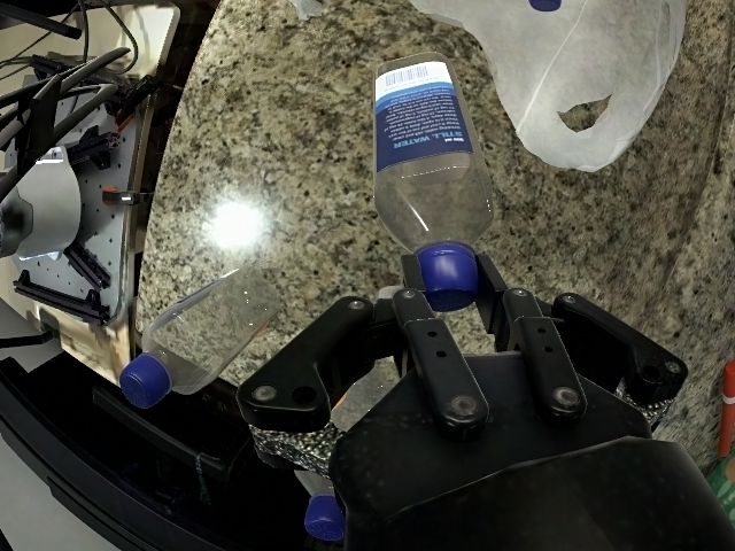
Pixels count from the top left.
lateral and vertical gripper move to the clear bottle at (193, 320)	157 mm left, then 51 mm down
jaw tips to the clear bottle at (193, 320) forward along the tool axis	27 mm
